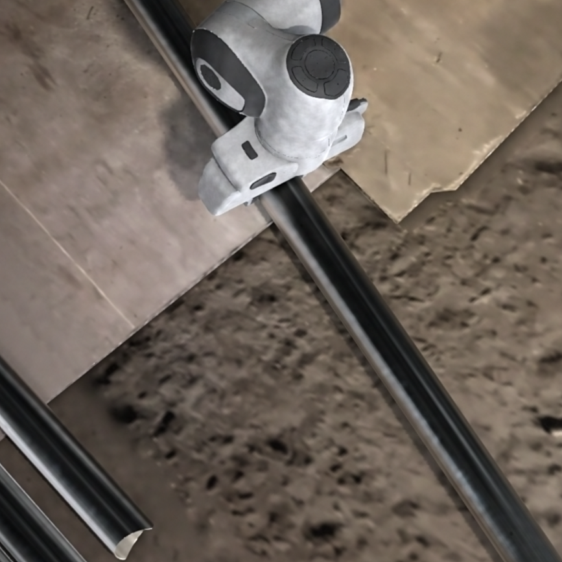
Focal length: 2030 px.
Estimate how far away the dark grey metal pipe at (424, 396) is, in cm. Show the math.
Physical size: about 5.3 cm
Endpoints: (402, 412), (442, 384)
Size in the image = sqrt((442 - 402)^2 + (412 - 384)^2) = 49 px
Distance from the camera = focal length * physical size / size in the image = 2030 * 5.3 / 49 = 219.6 cm
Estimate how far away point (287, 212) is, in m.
2.275
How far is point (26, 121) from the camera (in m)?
2.356
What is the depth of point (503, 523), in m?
2.155
